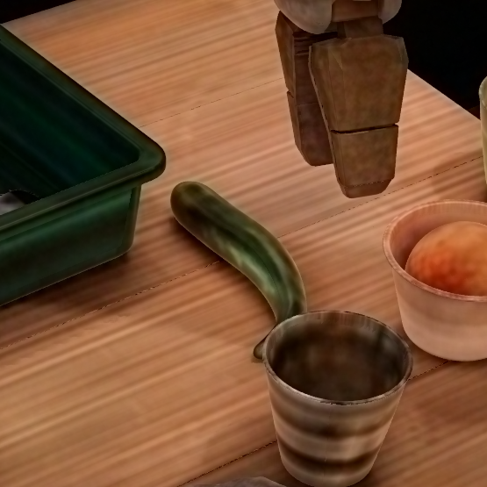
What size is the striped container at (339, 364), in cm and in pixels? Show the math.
Actual span ≈ 9.3 cm
Opposite edges: (329, 309), (359, 480)
Apparent span = √((359 - 329)² + (480 - 309)²) = 174 px
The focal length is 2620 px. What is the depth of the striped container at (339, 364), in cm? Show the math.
Distance from the camera = focal length · actual span / apparent span = 2620 · 9.3 / 174 = 140.0 cm
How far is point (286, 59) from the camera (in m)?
1.46
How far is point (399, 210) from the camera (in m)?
1.62
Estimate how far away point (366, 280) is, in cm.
156.0
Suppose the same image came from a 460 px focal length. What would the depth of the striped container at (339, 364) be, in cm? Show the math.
Distance from the camera = focal length · actual span / apparent span = 460 · 9.3 / 174 = 24.6 cm
